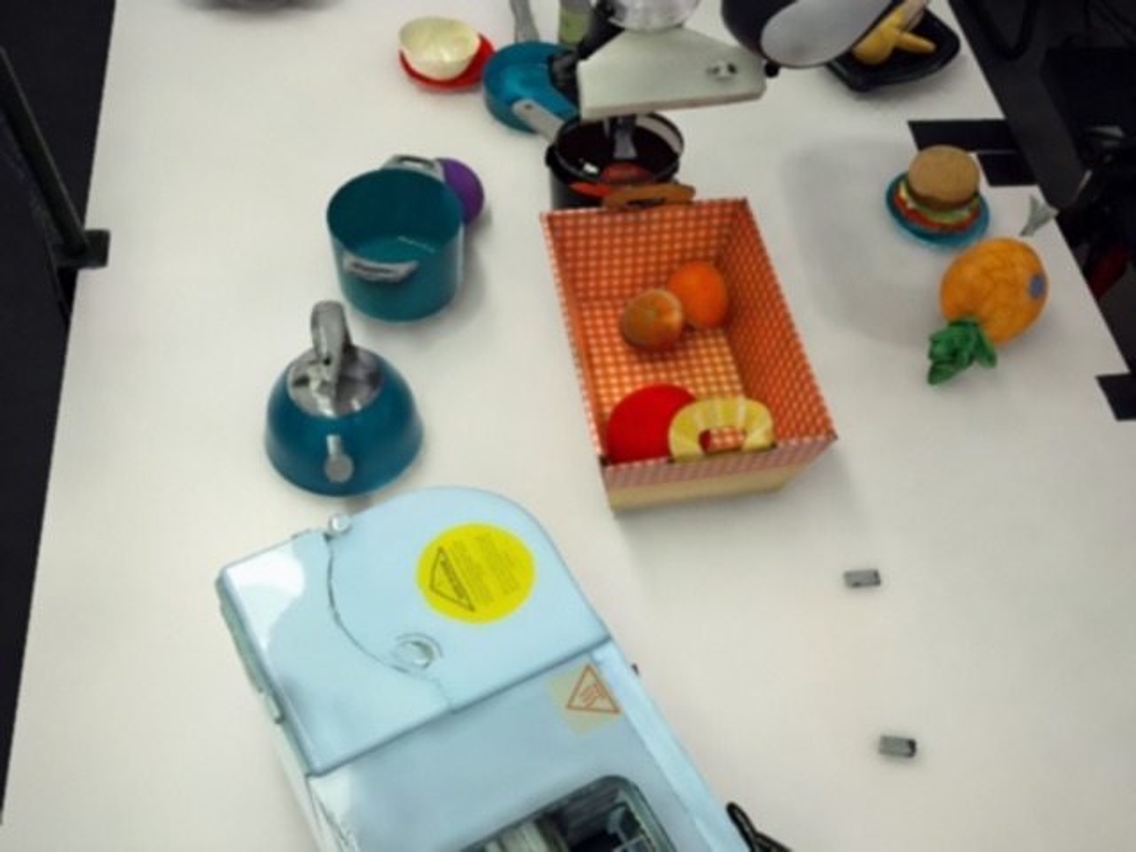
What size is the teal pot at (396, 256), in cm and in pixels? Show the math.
True size ≈ 14.8 cm
Opposite edges: (394, 154), (394, 322)
Size in pixels = 322 - 154 = 168 px
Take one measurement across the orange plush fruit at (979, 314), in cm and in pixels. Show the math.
True size ≈ 7.7 cm
Opposite edges: (940, 281), (1009, 340)
Size in pixels = √((1009 - 940)² + (340 - 281)²) = 91 px
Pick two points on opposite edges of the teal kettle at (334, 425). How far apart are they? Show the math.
True size ≈ 12.4 cm
Opposite edges: (262, 435), (422, 415)
Size in pixels = √((422 - 262)² + (435 - 415)²) = 161 px
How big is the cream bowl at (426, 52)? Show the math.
True size ≈ 7.8 cm
Opposite edges: (401, 47), (478, 47)
Size in pixels = 478 - 401 = 77 px
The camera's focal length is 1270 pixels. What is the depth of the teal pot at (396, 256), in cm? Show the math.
Distance from the camera = focal length × true size / size in pixels = 1270 × 14.8 / 168 = 111.9 cm
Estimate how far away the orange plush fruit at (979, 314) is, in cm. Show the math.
Distance from the camera = focal length × true size / size in pixels = 1270 × 7.7 / 91 = 107.5 cm
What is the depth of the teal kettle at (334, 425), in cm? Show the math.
Distance from the camera = focal length × true size / size in pixels = 1270 × 12.4 / 161 = 97.8 cm
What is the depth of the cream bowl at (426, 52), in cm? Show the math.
Distance from the camera = focal length × true size / size in pixels = 1270 × 7.8 / 77 = 128.6 cm
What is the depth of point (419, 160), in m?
1.112
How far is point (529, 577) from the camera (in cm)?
72.1
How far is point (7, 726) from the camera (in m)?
1.655
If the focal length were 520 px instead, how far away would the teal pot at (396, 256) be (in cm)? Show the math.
Distance from the camera = focal length × true size / size in pixels = 520 × 14.8 / 168 = 45.8 cm
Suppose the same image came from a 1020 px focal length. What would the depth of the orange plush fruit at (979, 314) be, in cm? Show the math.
Distance from the camera = focal length × true size / size in pixels = 1020 × 7.7 / 91 = 86.3 cm
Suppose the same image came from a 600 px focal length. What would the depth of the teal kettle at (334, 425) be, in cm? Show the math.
Distance from the camera = focal length × true size / size in pixels = 600 × 12.4 / 161 = 46.2 cm
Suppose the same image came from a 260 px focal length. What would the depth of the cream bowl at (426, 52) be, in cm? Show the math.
Distance from the camera = focal length × true size / size in pixels = 260 × 7.8 / 77 = 26.3 cm
